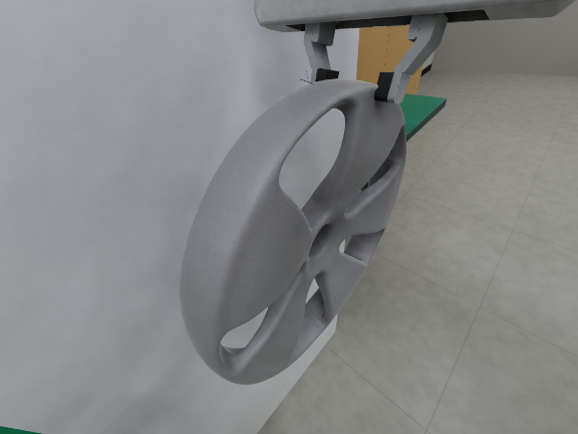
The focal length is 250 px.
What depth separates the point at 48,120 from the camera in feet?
0.536

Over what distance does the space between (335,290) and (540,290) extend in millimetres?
1482

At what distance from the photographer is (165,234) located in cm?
27.3

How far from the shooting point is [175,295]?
0.322 meters

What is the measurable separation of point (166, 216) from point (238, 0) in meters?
0.225

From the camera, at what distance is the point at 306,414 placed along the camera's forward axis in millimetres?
972

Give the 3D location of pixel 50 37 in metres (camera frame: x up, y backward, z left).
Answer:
(0.116, -0.150, 0.155)

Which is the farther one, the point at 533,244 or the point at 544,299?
the point at 533,244

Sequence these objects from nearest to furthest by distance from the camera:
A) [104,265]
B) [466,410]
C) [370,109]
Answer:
[370,109] < [104,265] < [466,410]

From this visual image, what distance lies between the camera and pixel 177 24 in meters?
0.202

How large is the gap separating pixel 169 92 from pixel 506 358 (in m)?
1.455

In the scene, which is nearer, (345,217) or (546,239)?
(345,217)

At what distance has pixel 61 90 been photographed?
0.534 ft

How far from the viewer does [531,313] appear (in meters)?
1.186

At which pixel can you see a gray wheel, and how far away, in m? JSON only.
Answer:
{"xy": [237, 217], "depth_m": 0.129}

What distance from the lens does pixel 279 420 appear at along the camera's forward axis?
3.160 ft

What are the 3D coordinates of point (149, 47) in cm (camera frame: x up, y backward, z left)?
(13.6, -19.3, 11.5)

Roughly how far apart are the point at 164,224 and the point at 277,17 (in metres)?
0.222
